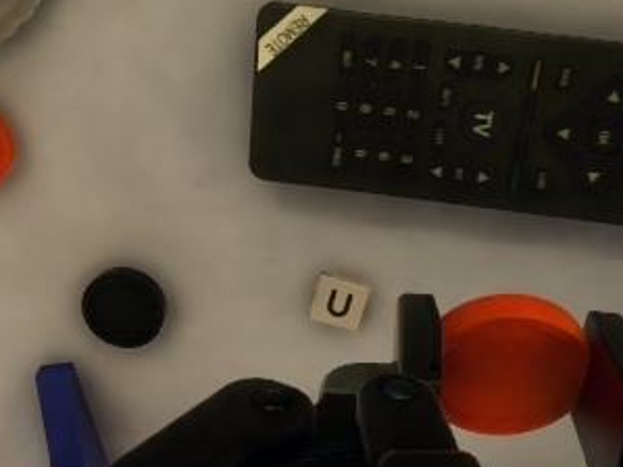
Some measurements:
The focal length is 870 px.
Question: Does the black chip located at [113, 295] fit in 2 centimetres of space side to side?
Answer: No.

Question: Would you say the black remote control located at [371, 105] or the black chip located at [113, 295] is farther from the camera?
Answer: The black chip.

